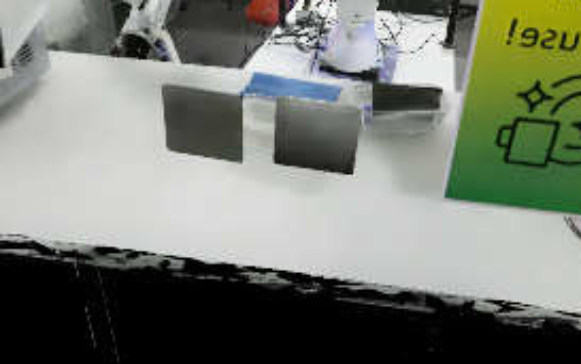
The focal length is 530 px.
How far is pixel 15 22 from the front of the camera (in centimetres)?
58.5

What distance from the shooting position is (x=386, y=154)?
2.974 feet

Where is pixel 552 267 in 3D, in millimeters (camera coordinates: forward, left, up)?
(698, -344, -108)

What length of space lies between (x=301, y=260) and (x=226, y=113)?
240 millimetres

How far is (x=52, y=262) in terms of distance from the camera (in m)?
0.761

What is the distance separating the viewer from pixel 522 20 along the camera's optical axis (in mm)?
449

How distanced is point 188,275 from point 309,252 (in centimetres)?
16.2

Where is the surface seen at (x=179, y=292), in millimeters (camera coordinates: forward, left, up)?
(750, 146, -142)

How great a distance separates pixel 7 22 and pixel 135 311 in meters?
0.421

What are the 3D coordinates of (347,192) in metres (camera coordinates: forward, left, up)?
(0.821, -0.090, -0.012)

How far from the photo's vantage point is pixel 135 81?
3.651 feet

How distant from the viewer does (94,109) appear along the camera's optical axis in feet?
3.335

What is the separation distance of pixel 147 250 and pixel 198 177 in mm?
164

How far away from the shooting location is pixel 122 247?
2.374 feet

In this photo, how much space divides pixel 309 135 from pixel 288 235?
0.223 meters

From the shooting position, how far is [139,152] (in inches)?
35.57

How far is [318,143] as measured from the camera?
56.3 cm
